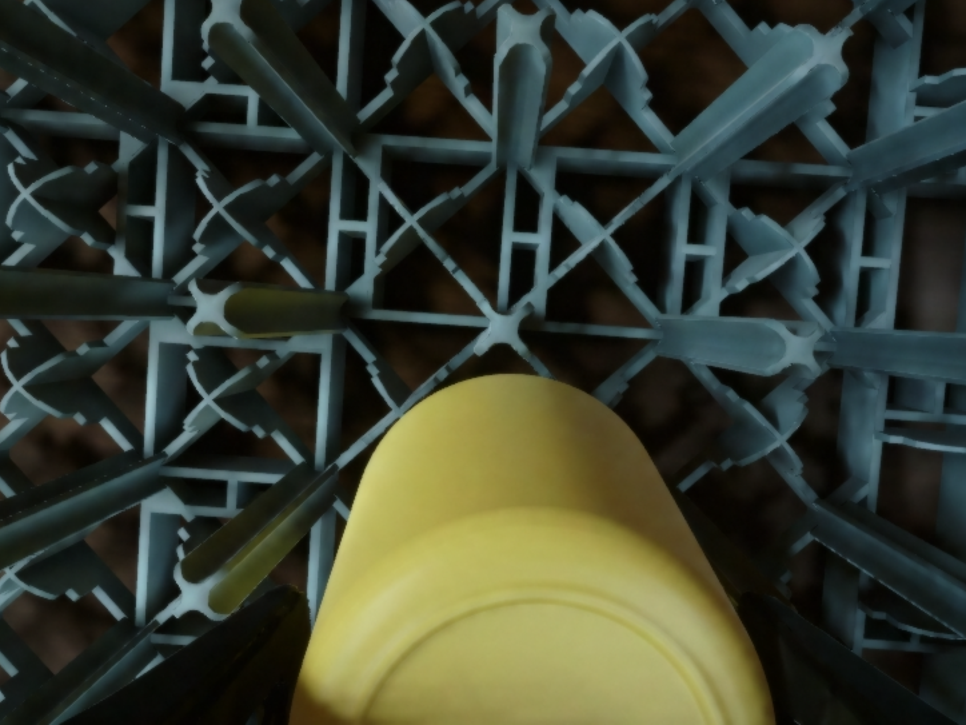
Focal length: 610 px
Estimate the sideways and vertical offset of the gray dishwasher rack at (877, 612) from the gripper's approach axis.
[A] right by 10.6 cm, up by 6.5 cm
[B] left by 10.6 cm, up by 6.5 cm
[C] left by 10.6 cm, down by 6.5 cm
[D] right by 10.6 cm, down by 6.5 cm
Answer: D
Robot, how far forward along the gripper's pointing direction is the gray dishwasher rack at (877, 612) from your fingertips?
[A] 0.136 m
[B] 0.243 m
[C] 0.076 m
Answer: C
